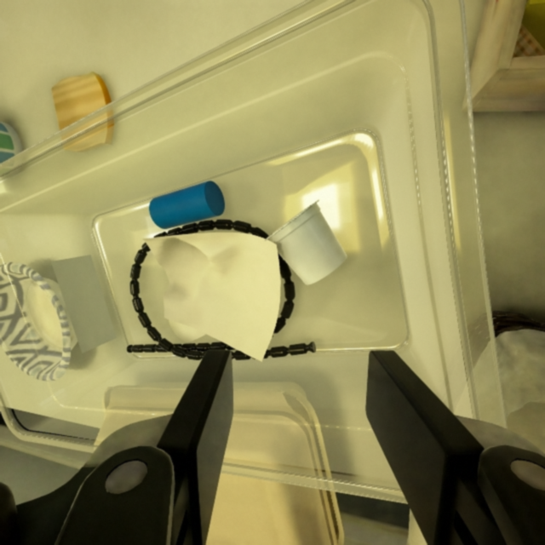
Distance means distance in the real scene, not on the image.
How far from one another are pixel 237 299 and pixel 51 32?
0.32 meters

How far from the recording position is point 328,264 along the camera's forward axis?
191 millimetres

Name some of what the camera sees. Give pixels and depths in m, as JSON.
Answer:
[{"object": "paper towel", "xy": [229, 279], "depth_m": 0.250}, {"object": "white coffee pod", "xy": [310, 249], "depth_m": 0.189}, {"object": "blue cylinder", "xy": [192, 203], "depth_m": 0.227}]

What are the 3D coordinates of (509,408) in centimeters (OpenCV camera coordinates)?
(10.5, 6.0, 12.5)

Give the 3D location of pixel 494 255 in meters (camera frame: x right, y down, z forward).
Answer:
(0.148, -0.011, 0.189)

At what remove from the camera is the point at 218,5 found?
217 mm

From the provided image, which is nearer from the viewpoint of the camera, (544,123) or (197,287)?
(544,123)

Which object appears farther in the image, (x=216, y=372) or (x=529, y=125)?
(x=529, y=125)

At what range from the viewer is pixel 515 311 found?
191 millimetres

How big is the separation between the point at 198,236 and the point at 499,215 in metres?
0.21

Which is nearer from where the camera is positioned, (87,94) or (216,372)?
(216,372)

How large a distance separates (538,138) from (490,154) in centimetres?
2.4

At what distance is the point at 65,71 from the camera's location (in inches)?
11.13

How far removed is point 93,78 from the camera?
0.26 metres

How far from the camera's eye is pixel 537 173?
17.2 cm

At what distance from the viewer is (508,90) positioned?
14.1 centimetres

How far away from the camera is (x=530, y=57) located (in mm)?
117
